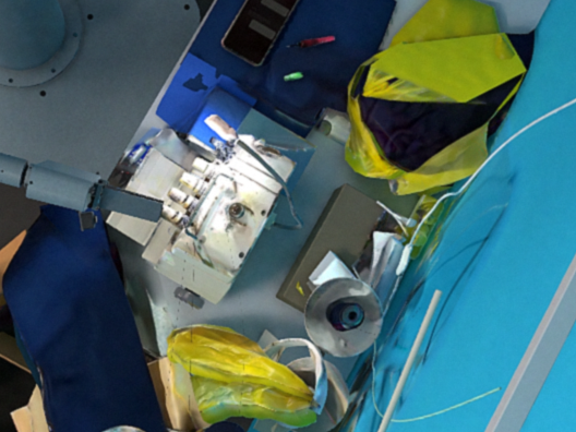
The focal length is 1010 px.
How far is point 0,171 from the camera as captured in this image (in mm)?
1447

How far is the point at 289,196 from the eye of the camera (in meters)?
1.485

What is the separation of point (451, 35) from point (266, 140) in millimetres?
390

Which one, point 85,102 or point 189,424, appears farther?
point 85,102

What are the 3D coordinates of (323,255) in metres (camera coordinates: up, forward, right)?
(-0.063, 1.605, 0.057)

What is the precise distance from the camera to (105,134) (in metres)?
2.055

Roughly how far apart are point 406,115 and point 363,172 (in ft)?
0.407

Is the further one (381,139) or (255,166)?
(381,139)

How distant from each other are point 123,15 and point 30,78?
0.232 m

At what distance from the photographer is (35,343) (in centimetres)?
156.9

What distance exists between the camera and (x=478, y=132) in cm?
162.7

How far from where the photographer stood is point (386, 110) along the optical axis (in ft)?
5.508

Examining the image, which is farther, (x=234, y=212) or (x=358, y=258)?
(x=358, y=258)

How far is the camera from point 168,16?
209.5 centimetres

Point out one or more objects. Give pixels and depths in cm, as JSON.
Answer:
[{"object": "yellow plastic bag", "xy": [291, 394], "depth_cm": 146.3}]

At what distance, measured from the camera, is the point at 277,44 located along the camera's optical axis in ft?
5.560

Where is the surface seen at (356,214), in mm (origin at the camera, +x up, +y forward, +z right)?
(3, 1618, 110)

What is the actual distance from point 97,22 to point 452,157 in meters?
0.852
